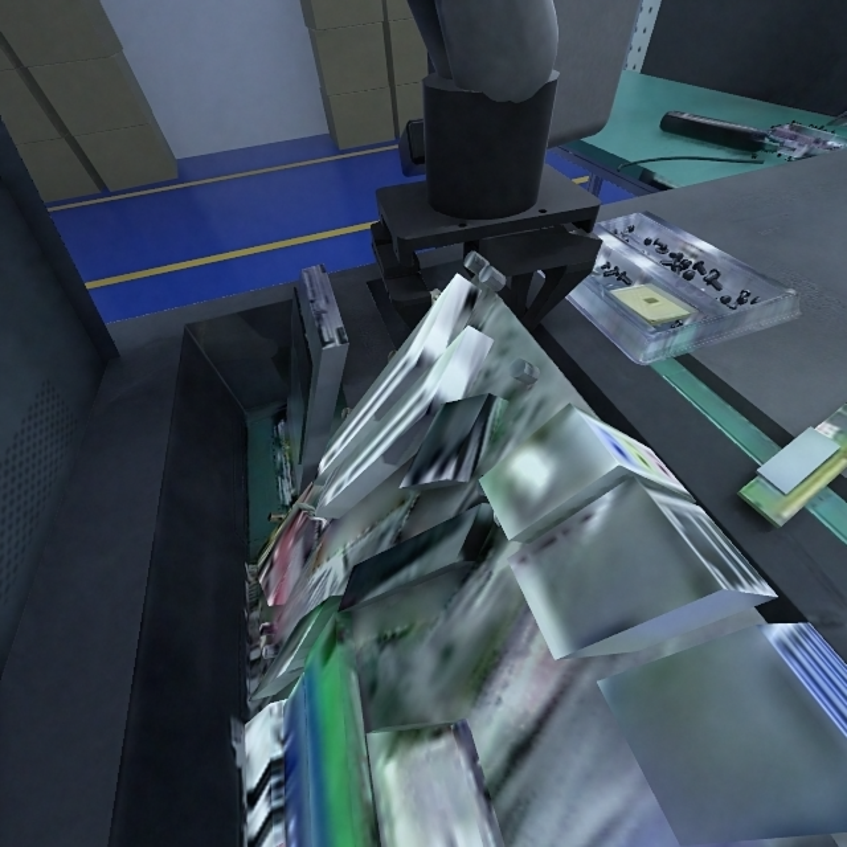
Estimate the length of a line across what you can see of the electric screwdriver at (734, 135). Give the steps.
Physical size ≈ 24.0 cm
Opposite edges: (660, 120), (796, 148)
Size in the image = √((796 - 660)² + (148 - 120)²) = 139 px
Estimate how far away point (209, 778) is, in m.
0.157
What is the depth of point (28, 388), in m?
0.177
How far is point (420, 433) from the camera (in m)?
0.137
